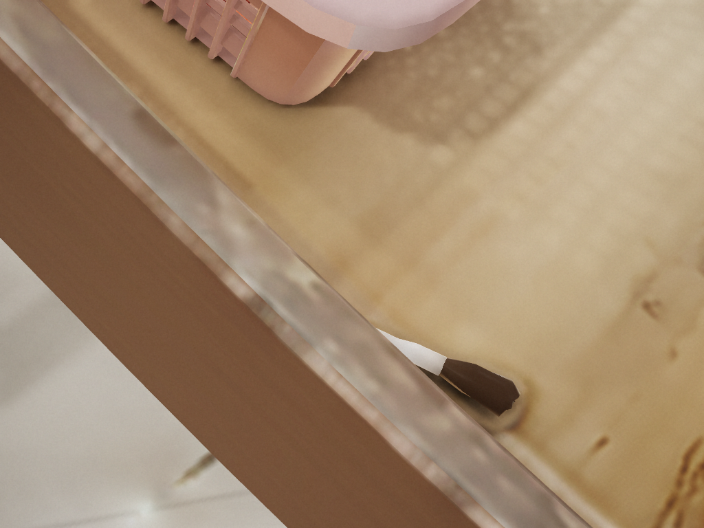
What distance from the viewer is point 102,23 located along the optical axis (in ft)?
0.962

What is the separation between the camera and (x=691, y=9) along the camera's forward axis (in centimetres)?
35.0

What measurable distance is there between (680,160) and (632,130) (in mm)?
14

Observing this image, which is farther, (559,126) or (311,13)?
(559,126)

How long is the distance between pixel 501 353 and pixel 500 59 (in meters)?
0.085

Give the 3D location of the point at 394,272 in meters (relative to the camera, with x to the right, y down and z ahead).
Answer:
(0.009, 0.002, 0.279)

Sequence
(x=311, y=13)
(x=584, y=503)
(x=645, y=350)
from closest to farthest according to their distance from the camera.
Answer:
(x=311, y=13), (x=584, y=503), (x=645, y=350)

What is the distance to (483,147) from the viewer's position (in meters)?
0.305

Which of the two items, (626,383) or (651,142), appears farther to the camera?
(651,142)

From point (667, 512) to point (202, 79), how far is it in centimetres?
14.3

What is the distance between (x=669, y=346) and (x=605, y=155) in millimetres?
53

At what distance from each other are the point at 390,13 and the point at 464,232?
76mm

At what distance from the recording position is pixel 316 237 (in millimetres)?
279

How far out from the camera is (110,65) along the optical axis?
0.288m

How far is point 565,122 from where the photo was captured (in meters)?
0.316

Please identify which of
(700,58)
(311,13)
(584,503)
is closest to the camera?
(311,13)

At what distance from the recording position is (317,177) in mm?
287

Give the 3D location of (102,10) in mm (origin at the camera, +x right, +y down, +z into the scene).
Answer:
(-59, -60, 295)

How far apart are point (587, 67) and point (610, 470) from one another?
0.370 feet

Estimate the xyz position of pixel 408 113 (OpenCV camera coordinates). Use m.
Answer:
(0.014, -0.036, 0.304)

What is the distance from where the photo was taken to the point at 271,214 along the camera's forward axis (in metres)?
0.279

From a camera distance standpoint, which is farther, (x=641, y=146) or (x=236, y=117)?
(x=641, y=146)

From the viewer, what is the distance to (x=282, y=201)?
0.281 m
